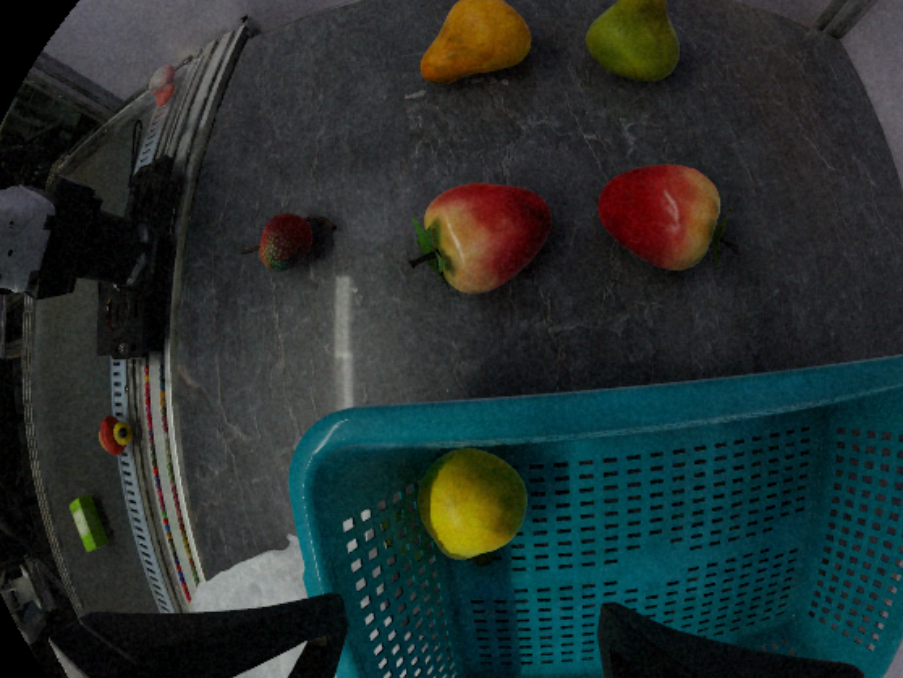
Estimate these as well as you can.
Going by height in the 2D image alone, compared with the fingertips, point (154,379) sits higher.
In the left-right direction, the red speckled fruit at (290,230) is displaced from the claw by 5.1 in to the left.
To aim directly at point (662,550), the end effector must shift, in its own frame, down.
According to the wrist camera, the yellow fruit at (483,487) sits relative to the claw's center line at 0.7 in up.
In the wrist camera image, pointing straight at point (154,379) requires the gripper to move up.
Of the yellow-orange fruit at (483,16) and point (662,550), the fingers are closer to point (662,550).
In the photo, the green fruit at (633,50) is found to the right of the gripper.
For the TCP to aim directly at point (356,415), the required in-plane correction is 1.7 in to the left and 2.3 in up.
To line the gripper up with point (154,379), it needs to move 12.9 in to the left.
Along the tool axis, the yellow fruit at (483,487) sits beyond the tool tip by 3.4 in.
